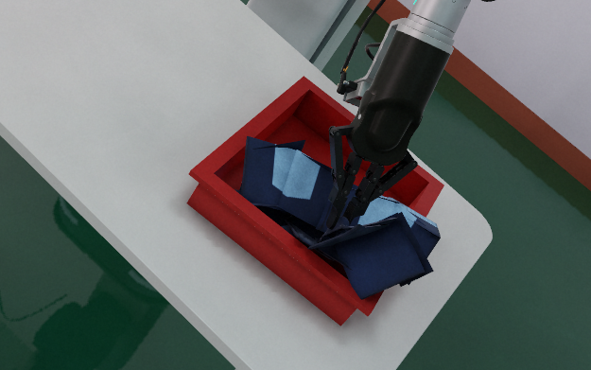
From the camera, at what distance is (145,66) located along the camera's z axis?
3.807 feet

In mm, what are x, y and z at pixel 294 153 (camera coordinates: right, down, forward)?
(-1, -41, 1038)

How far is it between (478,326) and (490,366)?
5.38 inches

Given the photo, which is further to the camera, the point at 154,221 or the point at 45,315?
the point at 45,315

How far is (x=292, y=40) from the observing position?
1.937 m

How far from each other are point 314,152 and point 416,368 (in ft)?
3.533

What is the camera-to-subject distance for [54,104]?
1014 millimetres

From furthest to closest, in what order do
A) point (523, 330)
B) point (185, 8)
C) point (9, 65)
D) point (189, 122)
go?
point (523, 330), point (185, 8), point (189, 122), point (9, 65)

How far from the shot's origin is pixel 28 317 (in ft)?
5.393

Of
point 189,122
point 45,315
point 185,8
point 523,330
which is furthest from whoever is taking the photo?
point 523,330

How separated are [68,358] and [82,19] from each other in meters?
0.769

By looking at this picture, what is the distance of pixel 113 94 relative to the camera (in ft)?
3.558

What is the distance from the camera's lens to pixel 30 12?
3.660 ft

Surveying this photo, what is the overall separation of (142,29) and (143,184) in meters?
0.330

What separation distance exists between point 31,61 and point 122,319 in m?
0.843

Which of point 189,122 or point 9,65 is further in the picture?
point 189,122

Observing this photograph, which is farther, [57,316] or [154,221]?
[57,316]

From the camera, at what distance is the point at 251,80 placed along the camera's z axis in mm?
1271

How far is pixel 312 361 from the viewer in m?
0.933

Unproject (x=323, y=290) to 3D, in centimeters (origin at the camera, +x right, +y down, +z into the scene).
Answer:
(3.5, 12.9, 97.9)

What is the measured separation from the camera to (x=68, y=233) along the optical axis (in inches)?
72.52

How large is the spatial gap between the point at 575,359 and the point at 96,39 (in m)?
1.919

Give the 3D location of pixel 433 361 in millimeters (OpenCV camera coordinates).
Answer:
(374, 480, 2151)
